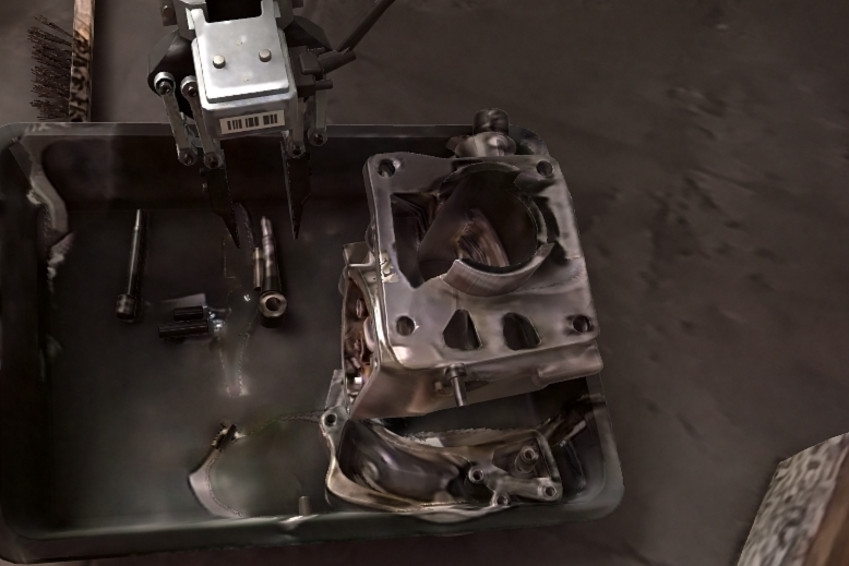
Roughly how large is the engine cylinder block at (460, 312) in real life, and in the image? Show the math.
Real size ≈ 13.8 cm
Endpoints: (427, 156), (479, 402)
Size in pixels = sqrt((479 - 427)^2 + (402 - 156)^2) = 251 px
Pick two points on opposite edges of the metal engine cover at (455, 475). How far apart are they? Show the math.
Real size ≈ 13.5 cm
Endpoints: (318, 433), (541, 502)
Size in pixels = sqrt((541 - 318)^2 + (502 - 433)^2) = 233 px
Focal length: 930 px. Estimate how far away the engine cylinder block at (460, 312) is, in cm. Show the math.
Depth = focal length * real size / size in pixels = 930 * 13.8 / 251 = 51.1 cm
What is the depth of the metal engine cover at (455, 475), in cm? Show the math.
Depth = focal length * real size / size in pixels = 930 * 13.5 / 233 = 53.9 cm
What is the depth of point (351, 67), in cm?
69.3
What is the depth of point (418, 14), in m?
0.721
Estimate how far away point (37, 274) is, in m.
0.586
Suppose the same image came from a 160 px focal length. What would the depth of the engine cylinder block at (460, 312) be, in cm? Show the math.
Depth = focal length * real size / size in pixels = 160 * 13.8 / 251 = 8.8 cm
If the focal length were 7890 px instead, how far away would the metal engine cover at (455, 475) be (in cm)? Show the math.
Depth = focal length * real size / size in pixels = 7890 * 13.5 / 233 = 457.1 cm
